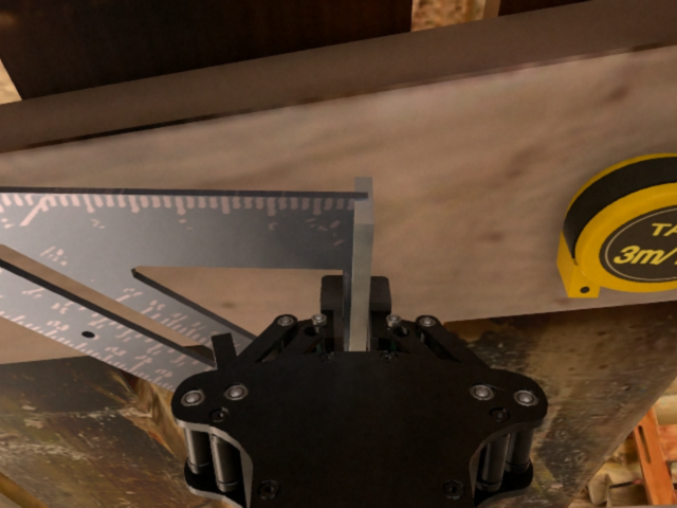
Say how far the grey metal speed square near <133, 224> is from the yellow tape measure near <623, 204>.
About 15.6cm
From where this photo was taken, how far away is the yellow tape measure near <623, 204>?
About 17.5cm
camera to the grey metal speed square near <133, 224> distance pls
About 15.7cm
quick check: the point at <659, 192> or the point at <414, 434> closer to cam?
The point at <414, 434>
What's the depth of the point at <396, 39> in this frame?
About 19.3cm
